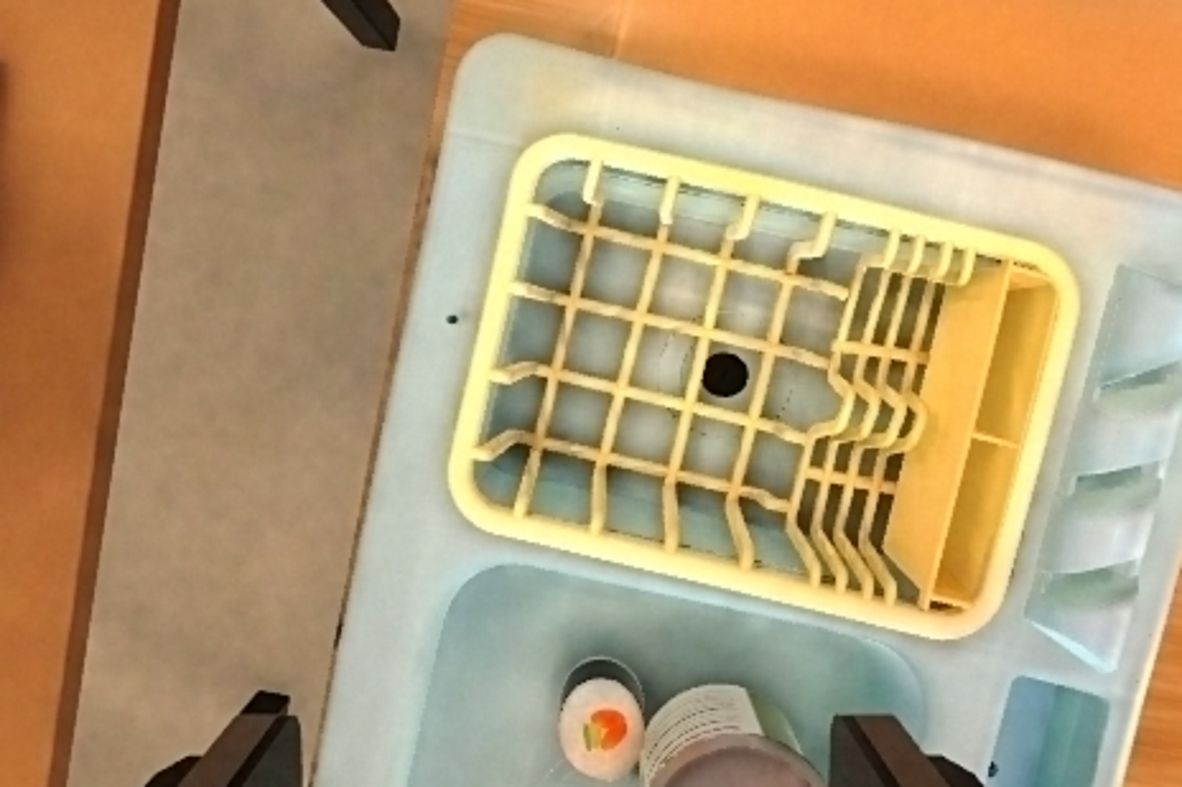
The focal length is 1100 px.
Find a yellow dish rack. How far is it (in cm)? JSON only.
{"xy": [976, 434], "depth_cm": 35.0}
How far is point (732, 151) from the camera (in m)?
0.35
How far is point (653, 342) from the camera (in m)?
0.41
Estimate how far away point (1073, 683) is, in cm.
36.3
